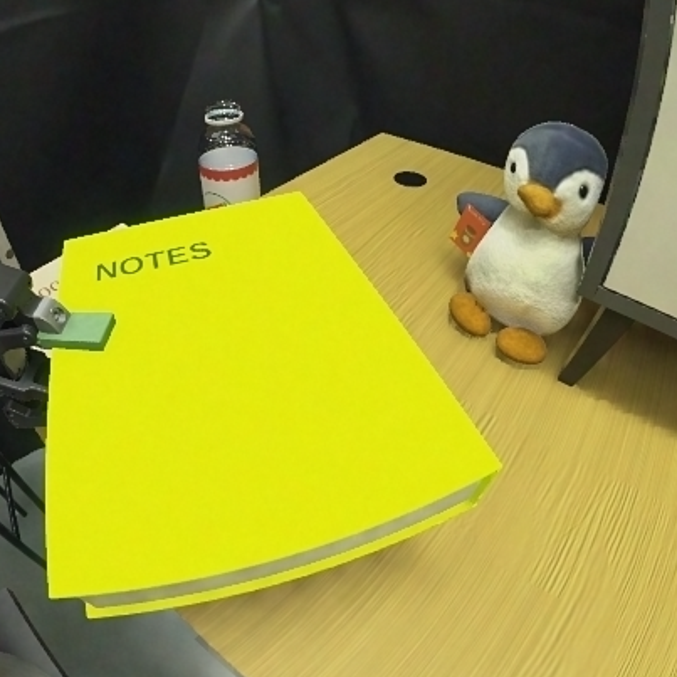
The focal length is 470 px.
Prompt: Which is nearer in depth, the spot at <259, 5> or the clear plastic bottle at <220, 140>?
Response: The clear plastic bottle at <220, 140>

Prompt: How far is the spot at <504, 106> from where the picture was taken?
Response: ~725 mm

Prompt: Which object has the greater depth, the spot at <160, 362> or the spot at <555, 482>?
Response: The spot at <555, 482>

